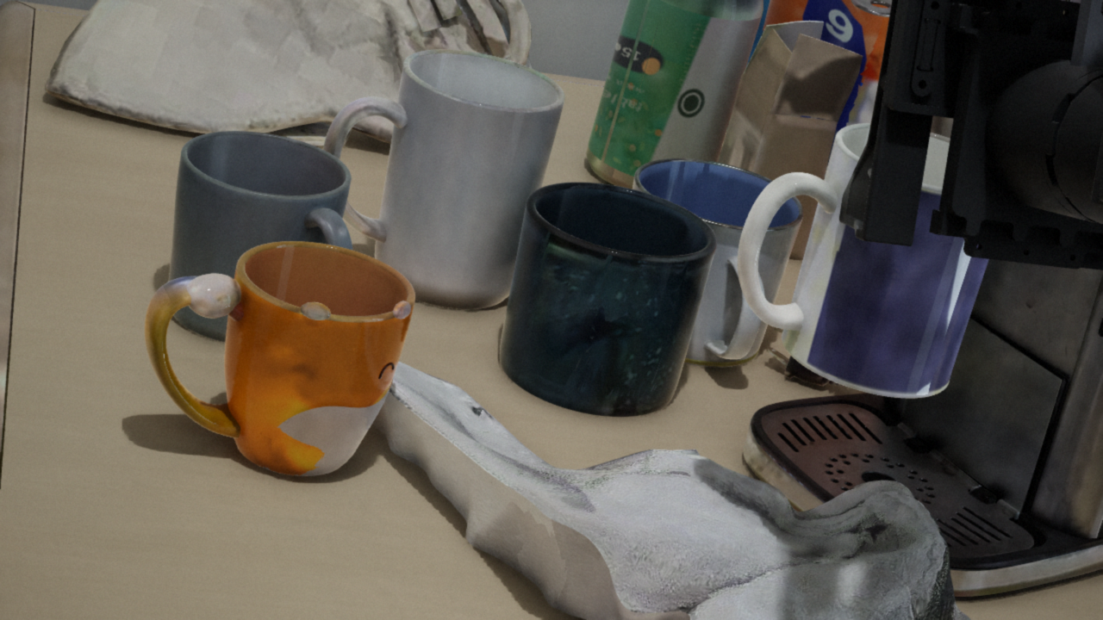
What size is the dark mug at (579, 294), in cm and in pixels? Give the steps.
True span: about 9.9 cm
Edges: (512, 277), (695, 323)
Span in the image = sqrt((695 - 512)^2 + (323 - 277)^2) = 189 px
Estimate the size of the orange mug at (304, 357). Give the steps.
True span: about 11.9 cm
Edges: (147, 308), (391, 385)
Span in the image = sqrt((391 - 147)^2 + (385 - 308)^2) = 256 px
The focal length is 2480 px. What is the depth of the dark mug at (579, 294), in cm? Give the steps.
Depth = focal length * true span / span in the image = 2480 * 9.9 / 189 = 129.9 cm
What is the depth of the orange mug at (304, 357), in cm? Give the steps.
Depth = focal length * true span / span in the image = 2480 * 11.9 / 256 = 115.3 cm
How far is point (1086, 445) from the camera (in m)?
1.220
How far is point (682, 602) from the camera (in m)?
1.078
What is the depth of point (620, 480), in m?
1.115
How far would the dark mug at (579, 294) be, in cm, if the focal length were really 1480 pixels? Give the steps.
Depth = focal length * true span / span in the image = 1480 * 9.9 / 189 = 77.5 cm
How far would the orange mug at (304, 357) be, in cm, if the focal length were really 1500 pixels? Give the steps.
Depth = focal length * true span / span in the image = 1500 * 11.9 / 256 = 69.7 cm
